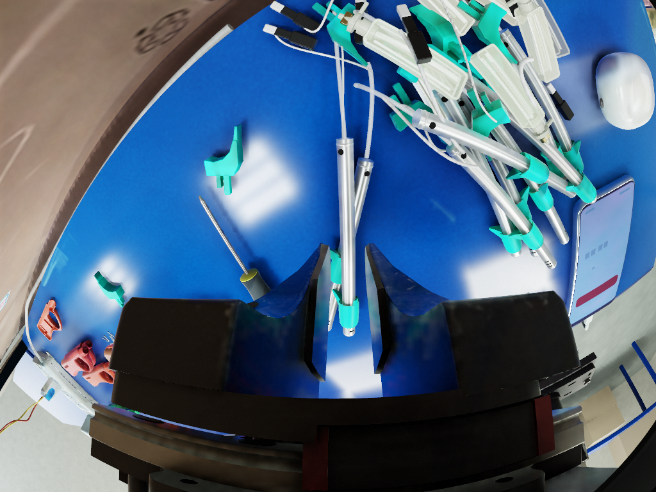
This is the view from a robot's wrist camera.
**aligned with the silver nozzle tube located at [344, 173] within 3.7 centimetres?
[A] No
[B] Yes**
B

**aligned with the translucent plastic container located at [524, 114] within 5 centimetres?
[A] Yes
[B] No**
B

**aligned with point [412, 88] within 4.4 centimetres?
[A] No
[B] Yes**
A

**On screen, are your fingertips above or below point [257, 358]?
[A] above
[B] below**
A

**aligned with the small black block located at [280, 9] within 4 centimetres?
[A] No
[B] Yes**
A

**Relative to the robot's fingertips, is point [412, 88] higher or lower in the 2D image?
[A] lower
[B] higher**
B

